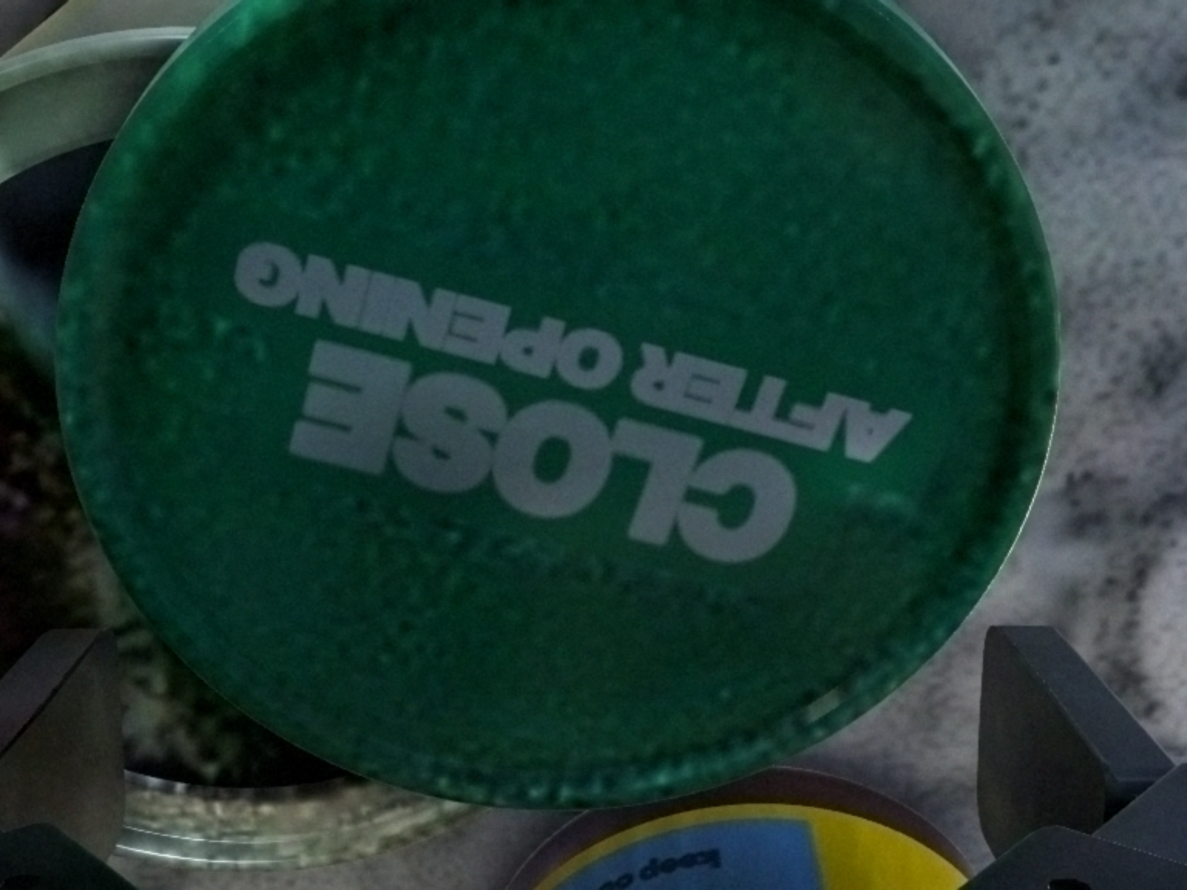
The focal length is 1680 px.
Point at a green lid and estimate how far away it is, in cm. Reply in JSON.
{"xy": [572, 266], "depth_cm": 13.9}
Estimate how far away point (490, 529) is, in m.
0.151
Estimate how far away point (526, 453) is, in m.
0.147
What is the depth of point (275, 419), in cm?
14.5
